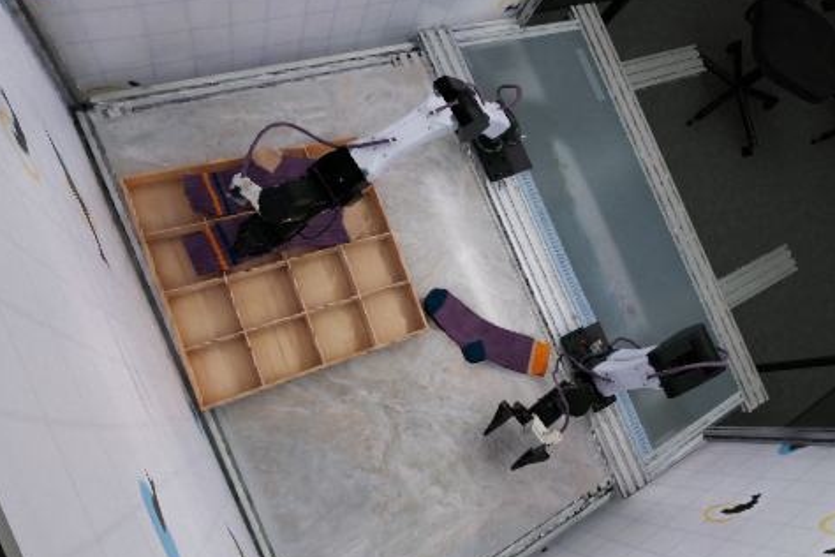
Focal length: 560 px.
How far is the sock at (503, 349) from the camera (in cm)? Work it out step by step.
Real size ~ 30.8 cm
Edge pixels: (428, 310), (545, 371)
Size in pixels = sqrt((545 - 428)**2 + (371 - 310)**2) = 132 px
Depth = focal length * real size / size in pixels = 560 * 30.8 / 132 = 130.7 cm
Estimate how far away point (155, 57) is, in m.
1.075
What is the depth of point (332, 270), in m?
1.168
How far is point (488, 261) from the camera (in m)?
1.325
